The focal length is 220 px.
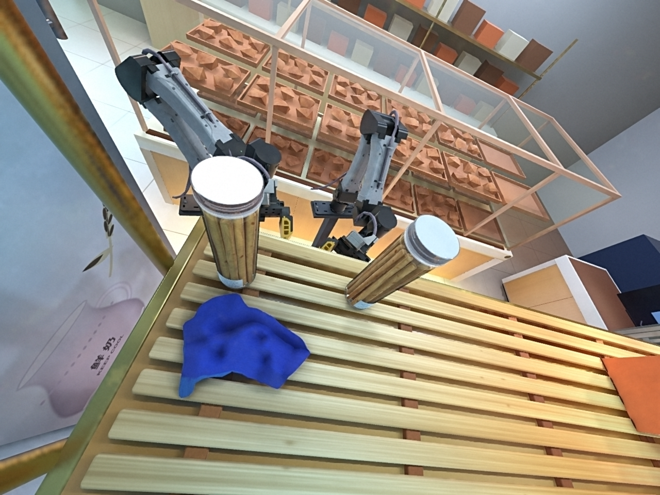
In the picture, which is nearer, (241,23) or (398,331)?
(398,331)

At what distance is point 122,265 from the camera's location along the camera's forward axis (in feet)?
2.088

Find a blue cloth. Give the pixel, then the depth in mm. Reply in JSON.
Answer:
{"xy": [231, 344], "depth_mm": 266}

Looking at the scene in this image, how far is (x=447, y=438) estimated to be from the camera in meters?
0.339

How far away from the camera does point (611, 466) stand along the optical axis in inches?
14.98

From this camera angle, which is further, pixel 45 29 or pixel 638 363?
pixel 638 363

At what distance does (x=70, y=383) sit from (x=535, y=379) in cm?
109.8

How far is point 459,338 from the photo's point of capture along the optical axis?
0.437m

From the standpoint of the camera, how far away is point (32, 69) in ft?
0.389

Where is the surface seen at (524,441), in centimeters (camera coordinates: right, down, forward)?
(31.8, 31.6, 35.4)

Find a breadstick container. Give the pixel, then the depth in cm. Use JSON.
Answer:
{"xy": [376, 277], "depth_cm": 28.6}

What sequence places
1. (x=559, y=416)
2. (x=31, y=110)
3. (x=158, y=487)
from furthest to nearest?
1. (x=559, y=416)
2. (x=158, y=487)
3. (x=31, y=110)

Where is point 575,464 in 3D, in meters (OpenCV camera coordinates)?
(0.410, 0.362, 0.362)

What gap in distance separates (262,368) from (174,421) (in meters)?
0.103

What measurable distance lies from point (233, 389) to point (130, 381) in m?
0.121

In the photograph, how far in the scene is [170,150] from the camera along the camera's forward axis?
4.284 feet

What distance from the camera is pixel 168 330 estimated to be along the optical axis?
297mm

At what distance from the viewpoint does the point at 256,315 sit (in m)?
0.293

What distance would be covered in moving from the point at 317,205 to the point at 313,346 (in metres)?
0.656
